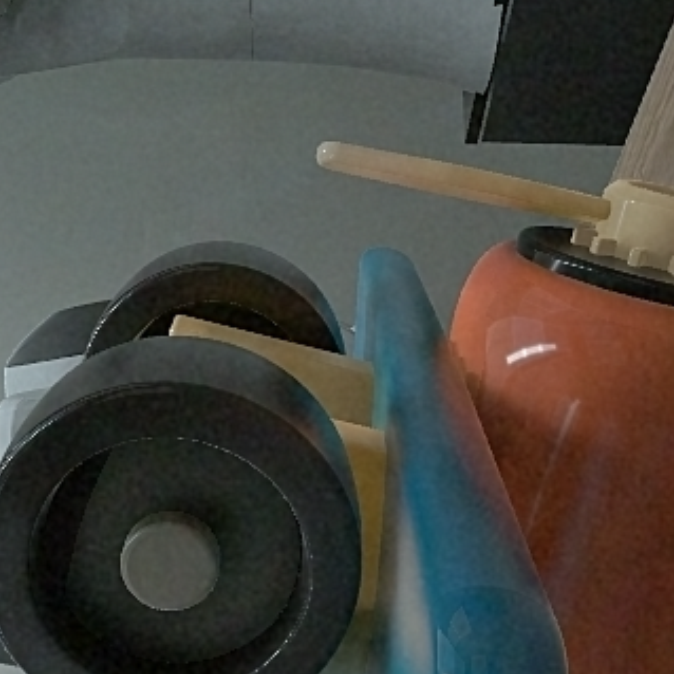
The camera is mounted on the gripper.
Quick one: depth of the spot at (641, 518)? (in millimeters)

approx. 213 mm

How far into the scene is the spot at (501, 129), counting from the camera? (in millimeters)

approx. 793 mm

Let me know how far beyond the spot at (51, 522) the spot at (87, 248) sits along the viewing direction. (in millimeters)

approx. 1080 mm

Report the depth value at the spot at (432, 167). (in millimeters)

approx. 228 mm

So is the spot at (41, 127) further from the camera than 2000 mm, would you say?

no

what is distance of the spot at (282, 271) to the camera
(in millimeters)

approx. 280 mm

